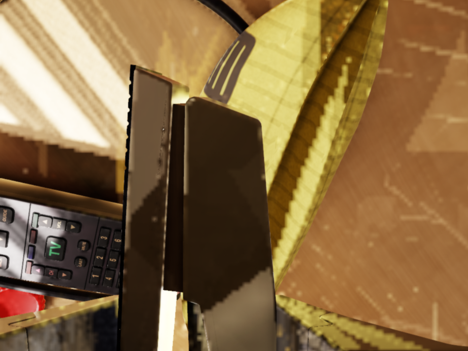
how do i move the hand so it points straight at the spot at (347, 134), left/right and up/down
Answer in mm. Return JSON. Use signs: + is left and up.

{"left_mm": -58, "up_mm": 49}

What's the forward offset of the spot at (347, 134) from the fingertips along the tool axis (mm)? Return JSON.

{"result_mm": 62}

fingertips to the spot at (78, 253) under 250 mm? Return JSON.

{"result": true}

